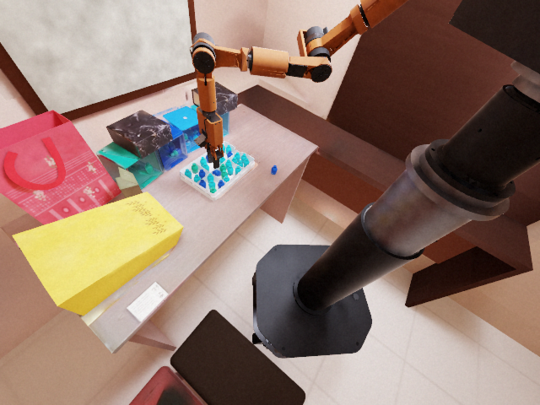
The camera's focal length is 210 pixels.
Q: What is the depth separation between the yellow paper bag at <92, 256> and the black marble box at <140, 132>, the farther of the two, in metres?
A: 0.157
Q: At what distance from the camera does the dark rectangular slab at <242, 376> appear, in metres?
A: 0.727
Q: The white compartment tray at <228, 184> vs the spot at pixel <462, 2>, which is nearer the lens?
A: spot at pixel <462, 2>
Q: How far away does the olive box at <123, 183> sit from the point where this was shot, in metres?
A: 0.648
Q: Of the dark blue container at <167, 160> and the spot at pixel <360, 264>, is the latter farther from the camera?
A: no
